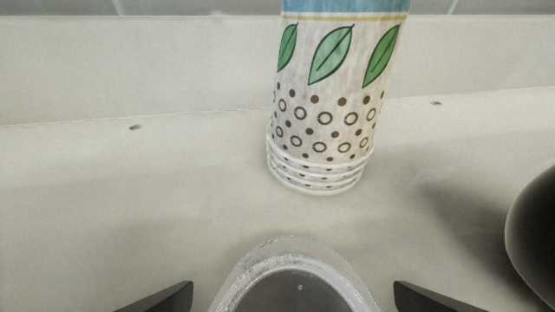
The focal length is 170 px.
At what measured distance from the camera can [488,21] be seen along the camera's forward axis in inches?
9.40

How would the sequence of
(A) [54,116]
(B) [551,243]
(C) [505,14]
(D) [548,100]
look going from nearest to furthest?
(B) [551,243] < (A) [54,116] < (C) [505,14] < (D) [548,100]

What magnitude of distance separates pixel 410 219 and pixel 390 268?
0.042 metres

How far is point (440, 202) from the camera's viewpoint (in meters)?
0.135

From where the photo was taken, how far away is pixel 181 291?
65 mm

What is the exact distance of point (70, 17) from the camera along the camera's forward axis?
17.0cm

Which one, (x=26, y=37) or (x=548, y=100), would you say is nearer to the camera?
(x=26, y=37)

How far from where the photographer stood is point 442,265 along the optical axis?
0.333 feet

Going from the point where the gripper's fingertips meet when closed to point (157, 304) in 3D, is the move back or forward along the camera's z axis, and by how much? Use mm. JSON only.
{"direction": "back", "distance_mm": 21}

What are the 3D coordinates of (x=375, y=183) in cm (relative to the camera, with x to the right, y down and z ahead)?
(8.4, 2.3, 14.9)

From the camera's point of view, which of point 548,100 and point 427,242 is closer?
point 427,242

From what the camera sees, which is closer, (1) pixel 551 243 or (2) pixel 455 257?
(1) pixel 551 243

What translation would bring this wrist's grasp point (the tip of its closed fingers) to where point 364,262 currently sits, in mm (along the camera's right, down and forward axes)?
(45, 3, 28)

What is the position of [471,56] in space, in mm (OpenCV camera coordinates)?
(299, -153, 268)

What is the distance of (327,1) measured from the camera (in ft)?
0.243

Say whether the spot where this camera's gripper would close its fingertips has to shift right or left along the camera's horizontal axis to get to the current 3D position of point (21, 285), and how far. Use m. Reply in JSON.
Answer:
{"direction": "left", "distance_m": 0.145}

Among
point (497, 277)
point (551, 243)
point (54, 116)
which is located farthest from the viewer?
point (54, 116)

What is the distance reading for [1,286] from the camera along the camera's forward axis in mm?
94

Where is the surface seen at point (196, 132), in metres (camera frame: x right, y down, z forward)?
(-0.098, -0.029, 0.210)

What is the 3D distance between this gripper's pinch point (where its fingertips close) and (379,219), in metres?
0.083

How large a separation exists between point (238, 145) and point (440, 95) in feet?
1.155

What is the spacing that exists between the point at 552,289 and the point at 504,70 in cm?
39.6

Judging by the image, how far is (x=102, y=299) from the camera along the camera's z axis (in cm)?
9.0

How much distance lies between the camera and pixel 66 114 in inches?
8.83

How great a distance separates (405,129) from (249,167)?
0.197 m

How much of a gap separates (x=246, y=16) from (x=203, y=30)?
0.051m

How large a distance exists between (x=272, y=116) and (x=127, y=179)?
0.138 metres
